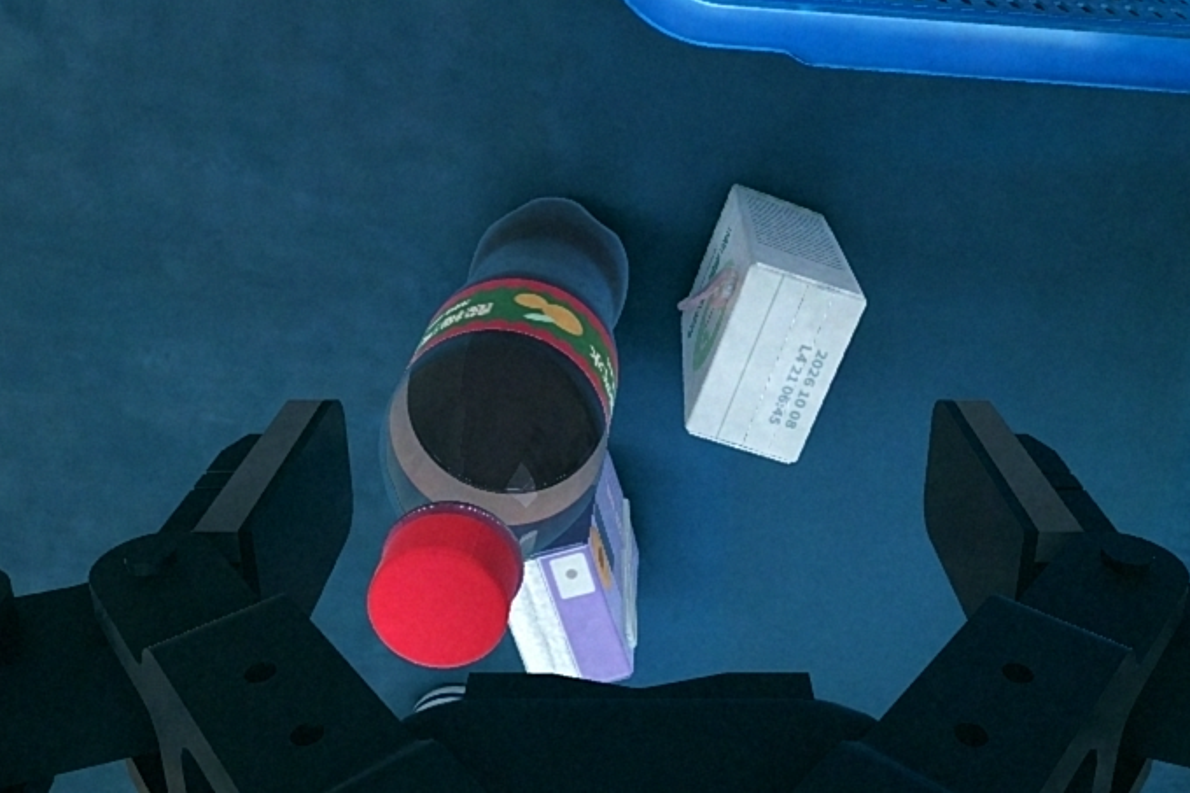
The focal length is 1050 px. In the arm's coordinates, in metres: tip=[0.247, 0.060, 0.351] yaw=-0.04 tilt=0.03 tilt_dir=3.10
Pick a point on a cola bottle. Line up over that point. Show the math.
Cola bottle: at (538, 435)
Where the gripper would land: (660, 112)
Gap right in the image ~ -0.028 m
Gap up in the image ~ -0.048 m
Image right, in the arm's axes = (cos(yaw), sin(yaw)) = (cos(-0.04), sin(-0.04)) = (0.999, -0.040)
Image up, in the arm's axes = (-sin(yaw), cos(yaw)) = (0.040, 0.999)
Move = gap right * image right + gap up * image up = -0.028 * (0.999, -0.040) + (-0.048) * (0.040, 0.999) = (-0.030, -0.047) m
Target = tip + move = (0.247, 0.060) + (-0.030, -0.047) = (0.217, 0.013) m
Length of the move = sqrt((-0.030)**2 + (-0.047)**2) = 0.056 m
Already lined up (within 0.02 m)? 0.056 >= 0.02, so no
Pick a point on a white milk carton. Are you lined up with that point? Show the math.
White milk carton: at (763, 336)
Where the gripper would land: (660, 112)
Gap right in the image ~ 0.035 m
Gap up in the image ~ -0.055 m
Image right, in the arm's axes = (cos(yaw), sin(yaw)) = (cos(-0.04), sin(-0.04)) = (0.999, -0.040)
Image up, in the arm's axes = (-sin(yaw), cos(yaw)) = (0.040, 0.999)
Move = gap right * image right + gap up * image up = 0.035 * (0.999, -0.040) + (-0.055) * (0.040, 0.999) = (0.033, -0.056) m
Target = tip + move = (0.247, 0.060) + (0.033, -0.056) = (0.280, 0.004) m
Length of the move = sqrt(0.033**2 + (-0.056)**2) = 0.065 m
Lined up (within 0.02 m)? 0.065 >= 0.02, so no
